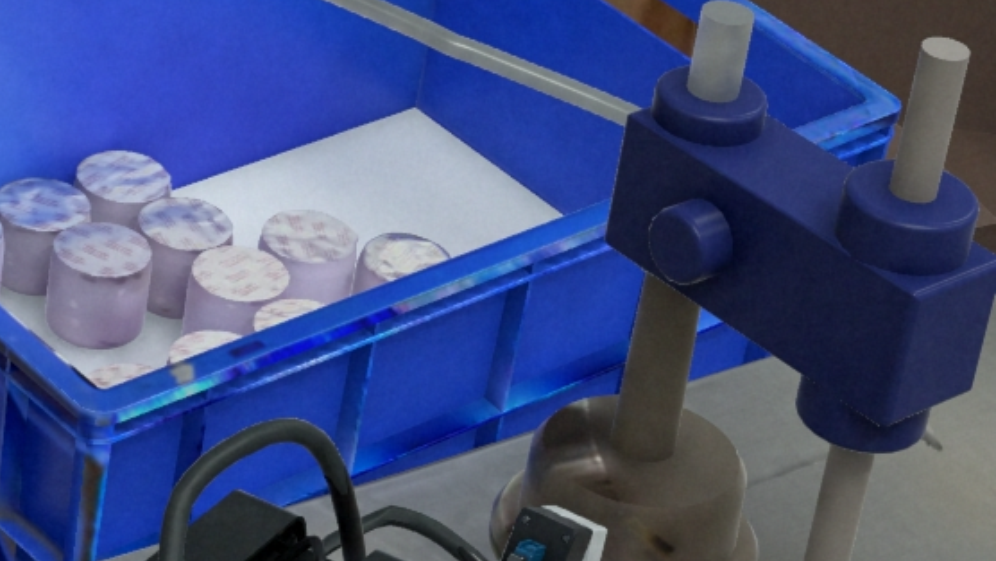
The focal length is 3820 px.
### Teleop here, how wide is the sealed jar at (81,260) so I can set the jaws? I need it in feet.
approx. 0.2 feet

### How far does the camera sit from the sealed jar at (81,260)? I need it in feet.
approx. 7.8 feet

